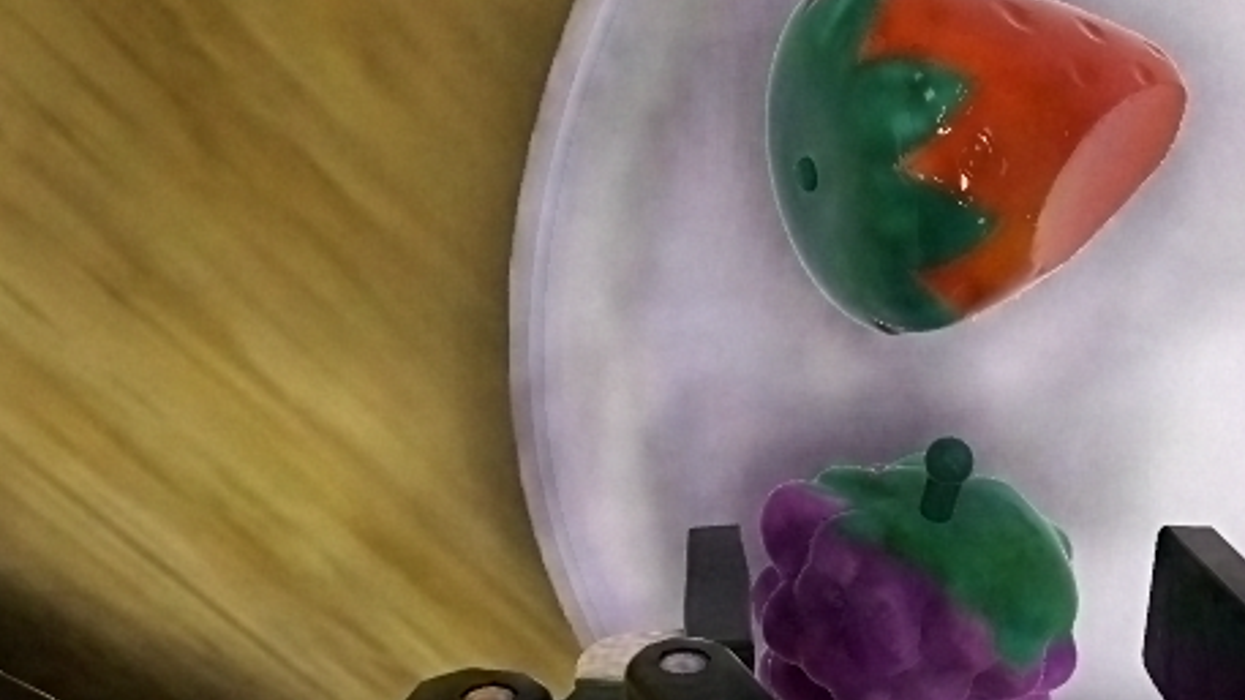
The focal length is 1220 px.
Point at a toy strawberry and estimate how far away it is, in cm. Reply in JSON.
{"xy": [982, 162], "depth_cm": 13.2}
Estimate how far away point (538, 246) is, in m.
0.159
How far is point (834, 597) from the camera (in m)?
0.168
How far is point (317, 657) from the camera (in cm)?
22.4
